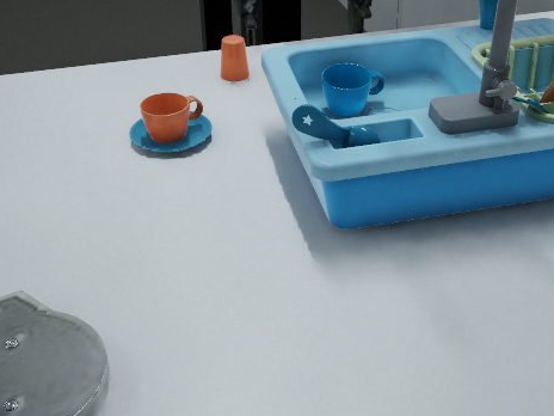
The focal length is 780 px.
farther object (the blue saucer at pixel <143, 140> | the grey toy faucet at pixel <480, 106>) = the blue saucer
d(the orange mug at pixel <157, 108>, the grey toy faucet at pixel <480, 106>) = 396 mm
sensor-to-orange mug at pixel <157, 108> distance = 949 mm
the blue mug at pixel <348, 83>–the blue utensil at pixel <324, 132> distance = 208 mm
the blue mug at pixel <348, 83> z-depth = 925 mm
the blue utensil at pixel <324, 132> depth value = 736 mm
